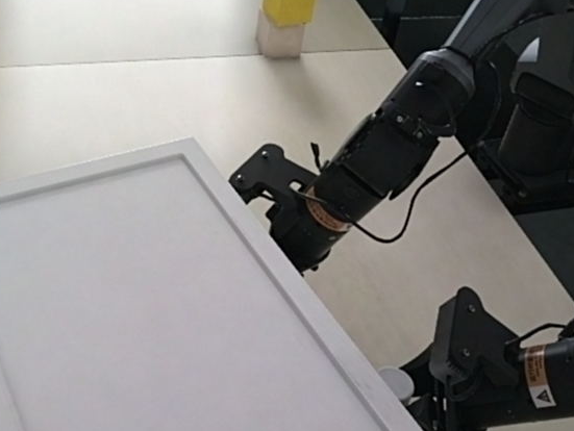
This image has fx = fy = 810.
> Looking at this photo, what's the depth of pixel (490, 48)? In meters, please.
approximately 0.716 metres
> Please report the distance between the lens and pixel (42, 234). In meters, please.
approximately 0.604 metres
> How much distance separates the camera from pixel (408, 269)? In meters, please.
approximately 0.975 metres
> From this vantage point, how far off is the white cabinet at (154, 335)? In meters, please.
approximately 0.551 metres
